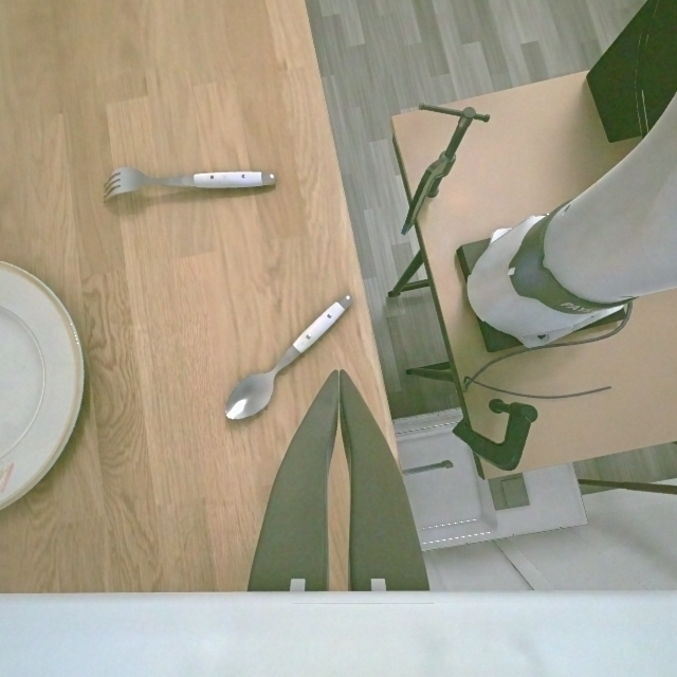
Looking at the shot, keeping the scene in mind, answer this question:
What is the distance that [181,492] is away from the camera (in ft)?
0.869

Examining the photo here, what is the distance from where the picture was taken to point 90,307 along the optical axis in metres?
0.283

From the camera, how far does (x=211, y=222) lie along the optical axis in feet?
0.944

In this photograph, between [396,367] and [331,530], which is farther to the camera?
[396,367]

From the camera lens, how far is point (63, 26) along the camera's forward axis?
0.313 metres

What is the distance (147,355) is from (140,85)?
1.028 feet

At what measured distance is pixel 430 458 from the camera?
0.905 metres

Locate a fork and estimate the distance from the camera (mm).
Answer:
(133,176), 272 mm

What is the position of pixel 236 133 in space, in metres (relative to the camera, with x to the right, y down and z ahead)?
(-0.115, -0.230, 0.296)

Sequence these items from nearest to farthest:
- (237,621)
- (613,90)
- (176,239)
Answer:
(237,621) → (176,239) → (613,90)

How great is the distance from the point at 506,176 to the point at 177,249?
50.5 cm

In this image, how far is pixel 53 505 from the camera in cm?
26.7

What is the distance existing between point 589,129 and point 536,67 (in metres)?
1.390

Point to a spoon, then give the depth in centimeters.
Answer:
(256, 394), 26.9 centimeters

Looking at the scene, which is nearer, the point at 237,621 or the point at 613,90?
the point at 237,621

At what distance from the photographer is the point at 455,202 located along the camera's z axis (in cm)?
43.3

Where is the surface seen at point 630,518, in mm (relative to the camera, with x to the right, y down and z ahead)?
(1003, 618, 903)

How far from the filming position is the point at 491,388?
0.394 meters

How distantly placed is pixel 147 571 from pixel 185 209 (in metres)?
0.373
